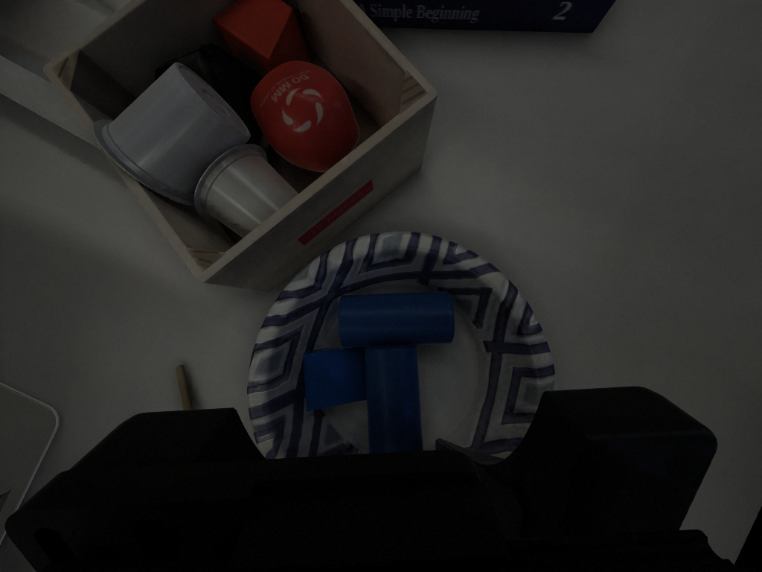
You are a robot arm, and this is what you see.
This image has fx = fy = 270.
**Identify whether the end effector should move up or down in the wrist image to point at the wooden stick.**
up

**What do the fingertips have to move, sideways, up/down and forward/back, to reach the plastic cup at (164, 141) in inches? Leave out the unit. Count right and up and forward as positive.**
-4, 6, 1

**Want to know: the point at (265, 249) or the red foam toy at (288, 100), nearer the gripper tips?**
point at (265, 249)

